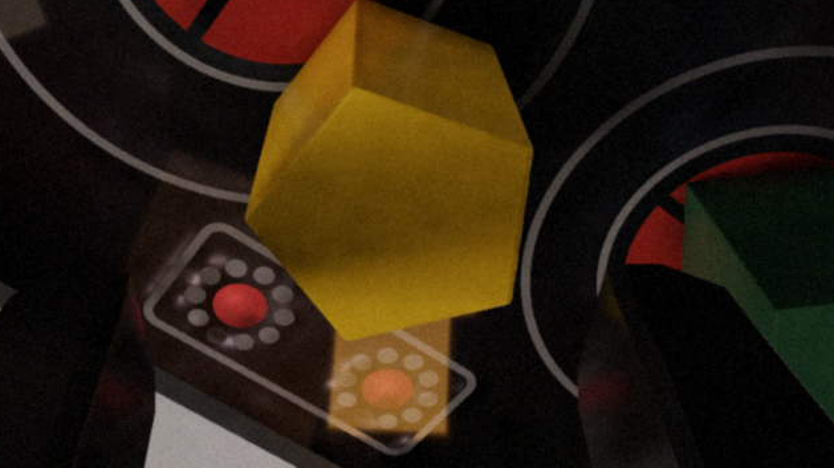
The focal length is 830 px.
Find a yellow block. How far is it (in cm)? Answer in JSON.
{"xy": [402, 198], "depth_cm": 10.9}
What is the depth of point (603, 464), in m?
0.091
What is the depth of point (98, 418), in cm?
7.9
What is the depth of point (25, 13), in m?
0.139
